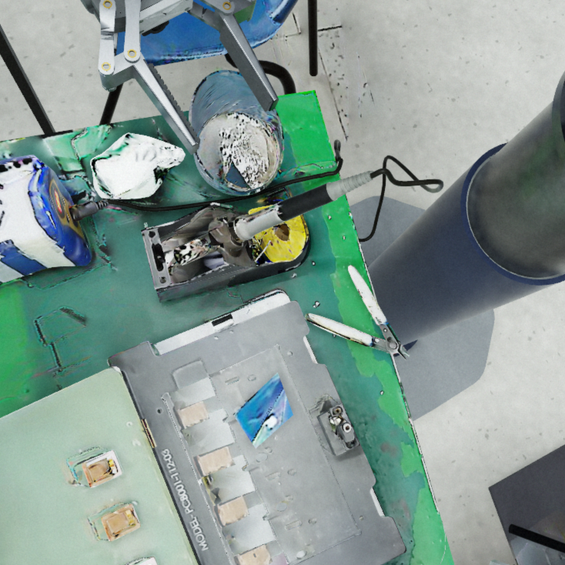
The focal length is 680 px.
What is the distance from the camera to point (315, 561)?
0.59 meters

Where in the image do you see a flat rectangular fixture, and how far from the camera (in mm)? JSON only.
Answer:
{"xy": [122, 487], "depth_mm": 564}

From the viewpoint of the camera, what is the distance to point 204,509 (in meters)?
0.59

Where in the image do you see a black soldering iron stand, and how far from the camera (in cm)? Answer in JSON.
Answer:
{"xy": [185, 265], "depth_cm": 73.8}

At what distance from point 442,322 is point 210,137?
20.66 inches

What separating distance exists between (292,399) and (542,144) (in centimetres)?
32.5

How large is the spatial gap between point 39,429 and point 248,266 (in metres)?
0.24

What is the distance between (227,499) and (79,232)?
314 millimetres

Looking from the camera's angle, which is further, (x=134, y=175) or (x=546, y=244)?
(x=134, y=175)

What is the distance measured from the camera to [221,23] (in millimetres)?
484

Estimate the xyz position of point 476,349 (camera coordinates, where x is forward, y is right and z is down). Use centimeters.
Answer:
(152.1, 44.2, 15.1)

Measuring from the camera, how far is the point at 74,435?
0.57 m

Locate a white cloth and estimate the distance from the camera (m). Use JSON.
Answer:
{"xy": [120, 178], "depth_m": 0.720}

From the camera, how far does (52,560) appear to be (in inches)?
21.56

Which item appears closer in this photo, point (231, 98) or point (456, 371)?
point (231, 98)

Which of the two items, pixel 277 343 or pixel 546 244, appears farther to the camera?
pixel 546 244

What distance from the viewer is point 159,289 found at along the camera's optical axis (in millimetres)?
671

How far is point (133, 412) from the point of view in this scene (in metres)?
0.58

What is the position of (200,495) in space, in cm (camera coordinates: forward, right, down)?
(59.2, -7.1, 18.4)

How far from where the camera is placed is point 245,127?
72.6cm
